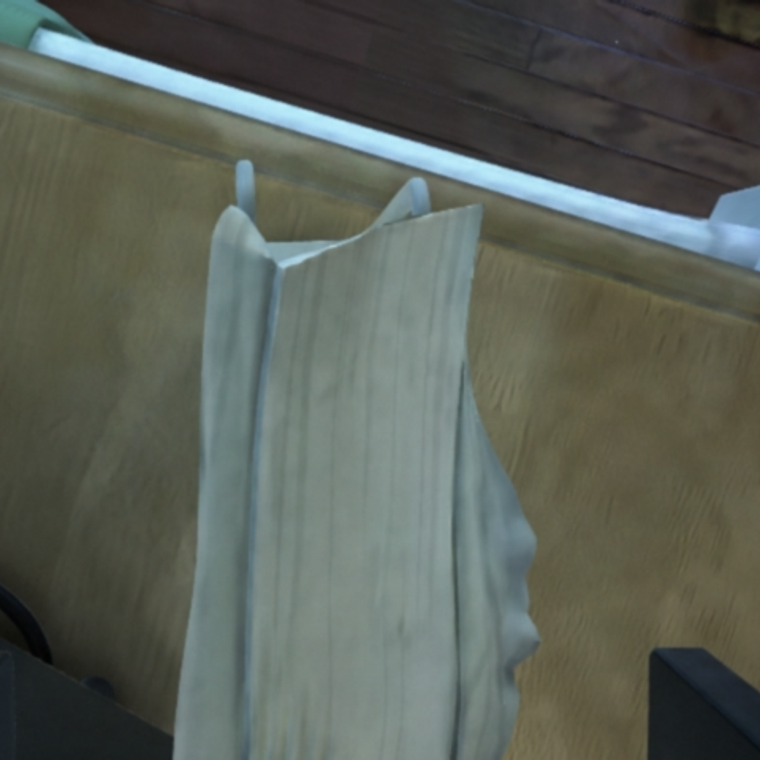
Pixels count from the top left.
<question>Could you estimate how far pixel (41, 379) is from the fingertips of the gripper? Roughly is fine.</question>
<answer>19 centimeters.</answer>
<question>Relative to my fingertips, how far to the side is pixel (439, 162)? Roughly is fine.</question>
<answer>5 centimeters to the right.</answer>
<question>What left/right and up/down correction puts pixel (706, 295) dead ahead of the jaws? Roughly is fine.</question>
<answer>12 centimeters to the right, 7 centimeters up.</answer>
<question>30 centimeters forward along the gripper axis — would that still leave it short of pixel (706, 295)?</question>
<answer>No.</answer>
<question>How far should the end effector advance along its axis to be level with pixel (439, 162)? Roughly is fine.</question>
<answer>25 centimeters.</answer>
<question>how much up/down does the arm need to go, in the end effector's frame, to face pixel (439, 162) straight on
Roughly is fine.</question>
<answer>12 centimeters up.</answer>
